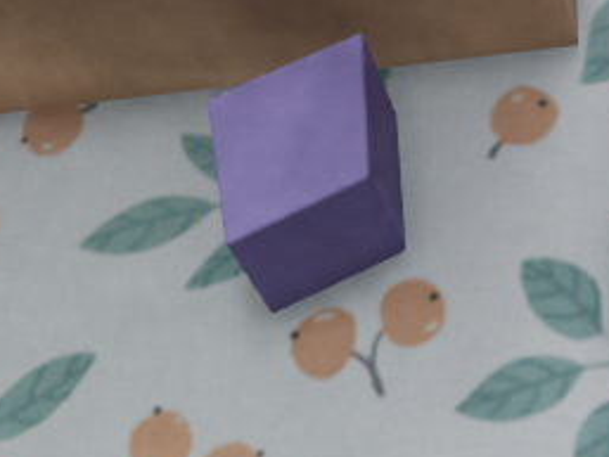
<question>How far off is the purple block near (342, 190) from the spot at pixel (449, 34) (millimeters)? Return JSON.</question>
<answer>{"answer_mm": 84}</answer>
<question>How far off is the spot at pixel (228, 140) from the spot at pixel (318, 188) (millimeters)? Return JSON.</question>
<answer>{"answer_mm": 35}</answer>
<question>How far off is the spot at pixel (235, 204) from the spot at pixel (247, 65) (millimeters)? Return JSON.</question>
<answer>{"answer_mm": 84}</answer>
